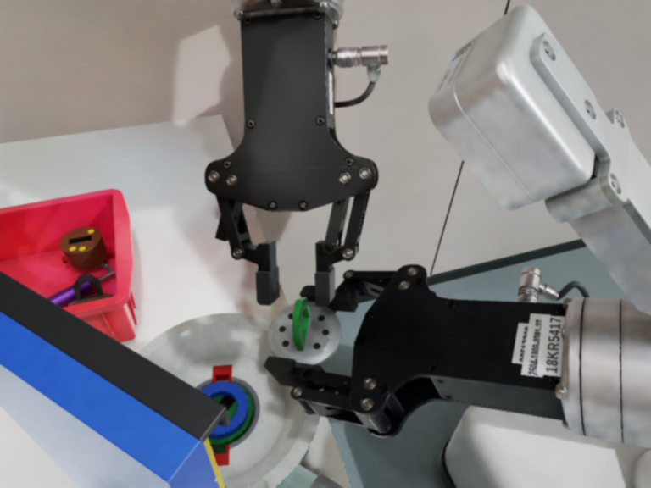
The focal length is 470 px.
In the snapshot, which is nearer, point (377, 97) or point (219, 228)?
point (219, 228)

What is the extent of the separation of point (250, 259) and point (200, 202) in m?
0.42

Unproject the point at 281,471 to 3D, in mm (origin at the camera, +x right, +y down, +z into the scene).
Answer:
(-26, 133, 274)

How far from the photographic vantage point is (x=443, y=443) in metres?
1.06

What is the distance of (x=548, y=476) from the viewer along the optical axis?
0.75 meters

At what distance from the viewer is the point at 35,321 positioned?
0.529 ft

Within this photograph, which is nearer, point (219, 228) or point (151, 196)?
point (219, 228)

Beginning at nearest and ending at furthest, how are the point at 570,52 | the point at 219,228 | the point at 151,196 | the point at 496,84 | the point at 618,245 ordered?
the point at 496,84 → the point at 618,245 → the point at 219,228 → the point at 151,196 → the point at 570,52

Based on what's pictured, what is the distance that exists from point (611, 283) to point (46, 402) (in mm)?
1600

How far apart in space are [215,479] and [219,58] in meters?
0.73

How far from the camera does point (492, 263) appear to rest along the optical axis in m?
1.42

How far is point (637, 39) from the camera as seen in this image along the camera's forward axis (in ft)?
3.34

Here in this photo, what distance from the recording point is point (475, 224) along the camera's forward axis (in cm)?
128.0

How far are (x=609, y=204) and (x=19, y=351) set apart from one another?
18.3cm

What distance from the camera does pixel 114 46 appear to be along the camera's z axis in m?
0.70

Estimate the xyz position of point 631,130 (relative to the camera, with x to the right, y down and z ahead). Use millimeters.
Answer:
(799, -298, 1221)

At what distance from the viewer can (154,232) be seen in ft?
1.98

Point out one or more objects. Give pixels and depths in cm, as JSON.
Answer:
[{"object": "brown cylinder", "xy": [78, 246], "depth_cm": 52.2}]
